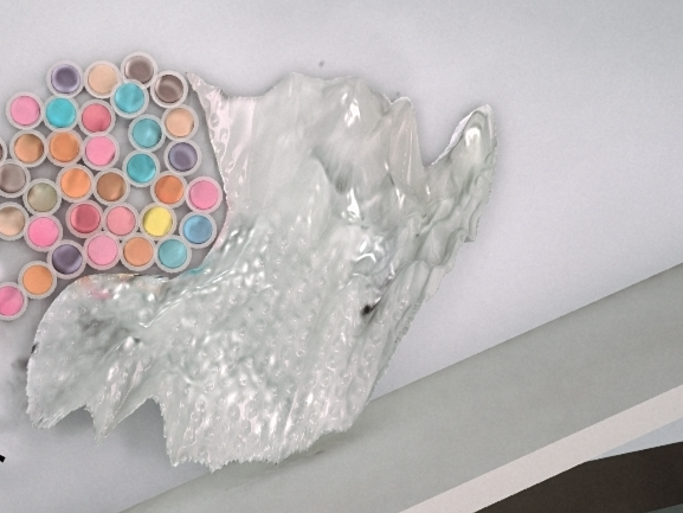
Input: If I'm looking through this camera, how far away is the clear bubble wrap bag at [336, 217] in mm?
Output: It's 674mm away.
Input: Is the point at [536, 232] more in the foreground than the point at [343, 388]? Return a boolean.
Output: false
Input: Camera distance of the point at [514, 179] in mm?
Output: Somewhere near 737mm.
Input: Is the point at [1, 254] more in the foreground than the point at [624, 111]? Return a boolean.
Output: true
Input: Depth reading at the point at [337, 84] in mm?
Output: It's 692mm away.
Input: Please report the distance between the lens and the point at [417, 145]. Measure in mm.
Output: Estimated at 704mm.
Input: Please give distance of the point at [514, 179] from the clear bubble wrap bag at [336, 217]. Measure in mm.
Output: They're about 142mm apart.
